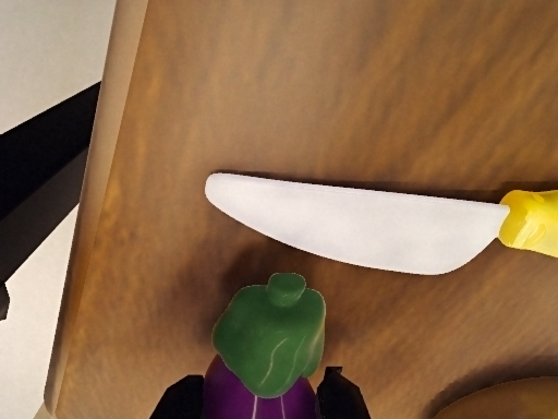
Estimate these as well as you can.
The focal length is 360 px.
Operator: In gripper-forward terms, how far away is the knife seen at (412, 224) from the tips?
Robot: 11 mm
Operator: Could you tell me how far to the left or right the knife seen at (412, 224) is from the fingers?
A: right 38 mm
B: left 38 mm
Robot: A: right 38 mm
